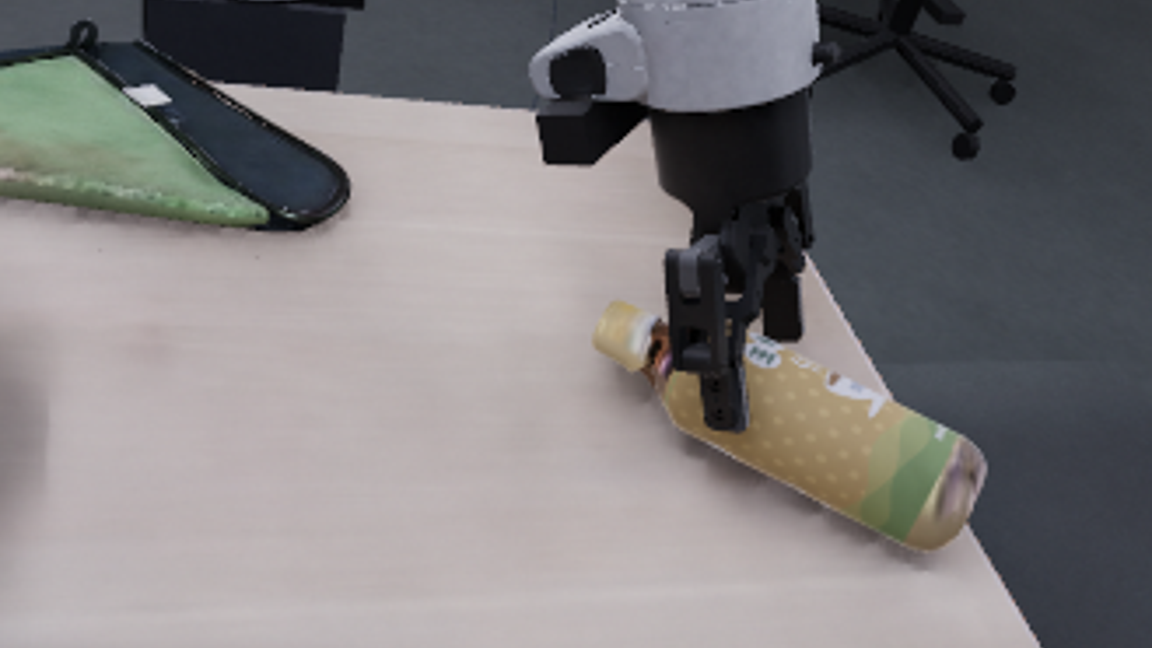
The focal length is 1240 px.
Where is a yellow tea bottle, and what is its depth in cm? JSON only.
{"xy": [859, 467], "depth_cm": 61.0}
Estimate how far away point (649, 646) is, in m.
0.550
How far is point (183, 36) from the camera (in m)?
0.915
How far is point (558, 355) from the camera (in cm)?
68.9
